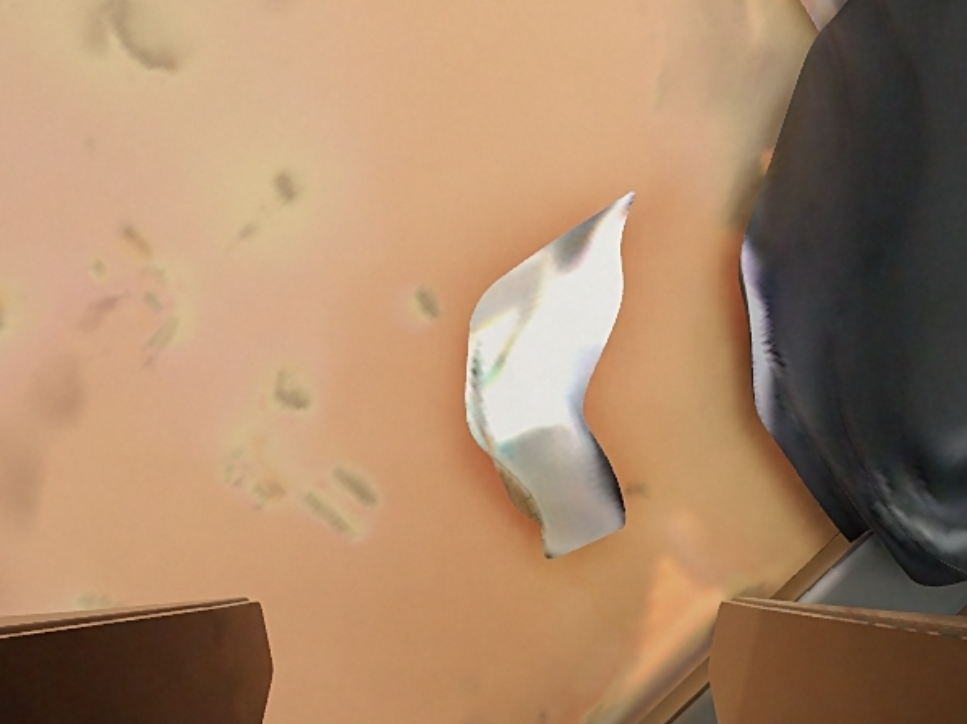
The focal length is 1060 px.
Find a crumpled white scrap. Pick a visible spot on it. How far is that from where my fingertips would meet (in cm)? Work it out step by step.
Where the fingertips would meet: at (490, 632), depth ≈ 12.1 cm
Crumpled white scrap: at (551, 350), depth ≈ 19.9 cm
Ahead = object depth - fingertip depth = 19.9 - 12.1 = 7.8 cm
Right of the fingertips ≈ 1.1 cm
Down from the fingertips ≈ -4.3 cm
Distance = √(ahead² + right² + down²) = √(7.8² + 1.1² + (-4.3)²) = 9.0 cm
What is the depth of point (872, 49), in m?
0.19
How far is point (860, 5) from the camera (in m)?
0.20
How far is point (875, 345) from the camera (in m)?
0.19
